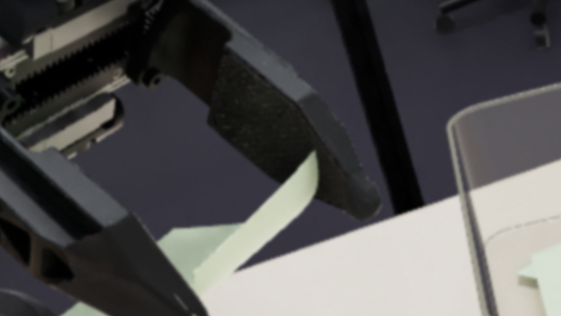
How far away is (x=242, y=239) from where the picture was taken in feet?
0.782

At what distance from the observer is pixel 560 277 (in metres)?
0.373

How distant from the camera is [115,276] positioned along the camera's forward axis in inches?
8.79

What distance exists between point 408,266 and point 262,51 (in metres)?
0.183

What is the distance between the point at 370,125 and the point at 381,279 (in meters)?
0.979

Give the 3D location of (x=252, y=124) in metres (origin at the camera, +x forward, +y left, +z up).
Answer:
(0.272, 0.007, 0.009)

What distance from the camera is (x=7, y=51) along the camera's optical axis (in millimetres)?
246

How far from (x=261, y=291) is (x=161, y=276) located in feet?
0.736

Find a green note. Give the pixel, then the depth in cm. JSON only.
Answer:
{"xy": [235, 244], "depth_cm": 23.6}

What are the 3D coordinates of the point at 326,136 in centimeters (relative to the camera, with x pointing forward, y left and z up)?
(25.8, -1.1, 0.5)

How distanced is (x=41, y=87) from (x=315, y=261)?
20.5 centimetres

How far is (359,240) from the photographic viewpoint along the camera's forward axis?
45.8cm

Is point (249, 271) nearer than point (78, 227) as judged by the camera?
No

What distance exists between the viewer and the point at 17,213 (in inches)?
8.96

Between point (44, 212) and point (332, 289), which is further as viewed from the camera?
point (332, 289)

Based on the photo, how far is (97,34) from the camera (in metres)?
0.267

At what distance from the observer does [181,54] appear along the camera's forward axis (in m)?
0.288
